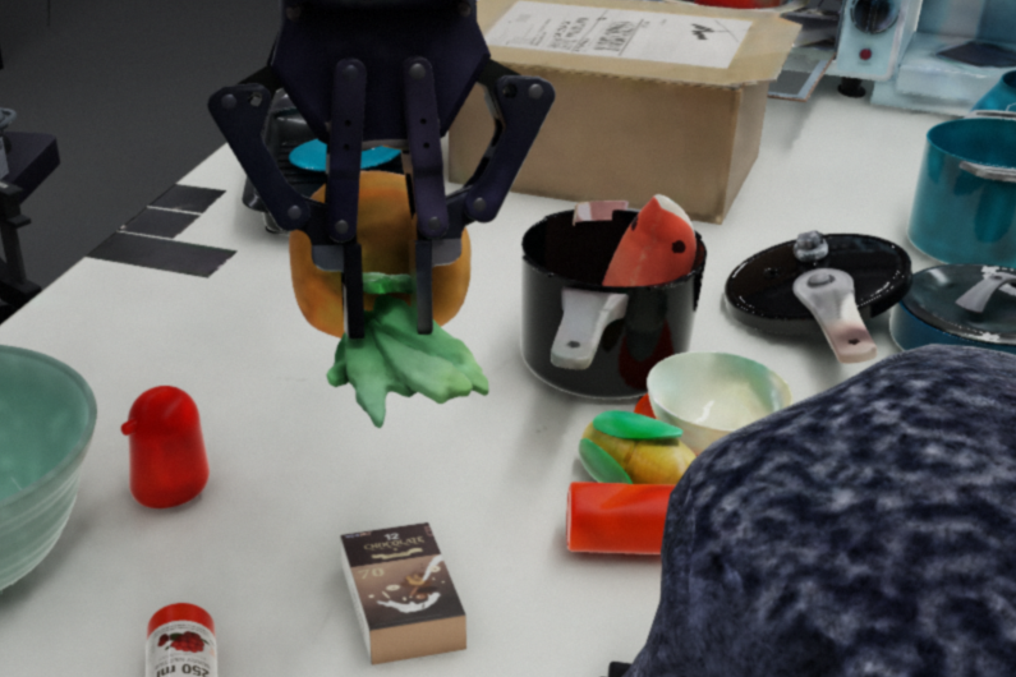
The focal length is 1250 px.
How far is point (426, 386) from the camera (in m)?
0.476
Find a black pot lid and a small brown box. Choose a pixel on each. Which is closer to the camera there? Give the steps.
Black pot lid: at (833, 294), depth ≈ 81.1 cm
Small brown box: at (422, 593), depth ≈ 60.4 cm
Comparison: 60.4 < 81.1
Closer: small brown box
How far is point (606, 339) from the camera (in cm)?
74.9
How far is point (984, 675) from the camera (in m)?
0.381
